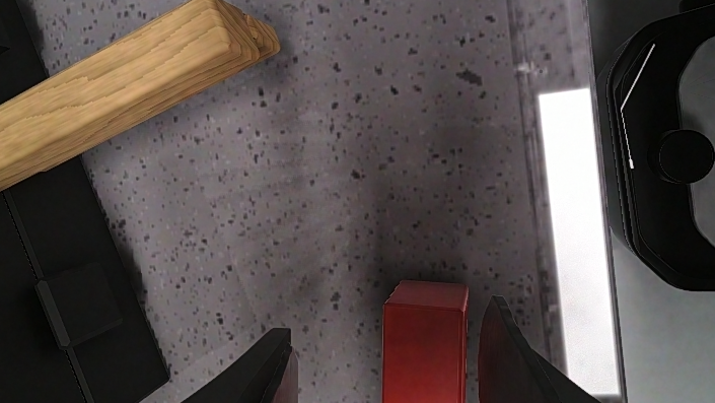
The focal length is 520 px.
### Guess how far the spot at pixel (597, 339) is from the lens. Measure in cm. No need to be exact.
14 cm

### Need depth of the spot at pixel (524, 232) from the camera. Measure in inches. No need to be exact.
6 in

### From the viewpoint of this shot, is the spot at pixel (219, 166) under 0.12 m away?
nope

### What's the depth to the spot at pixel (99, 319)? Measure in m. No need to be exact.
0.15 m

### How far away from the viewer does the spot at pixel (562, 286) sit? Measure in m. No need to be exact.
0.14 m

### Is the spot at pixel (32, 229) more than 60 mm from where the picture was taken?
yep

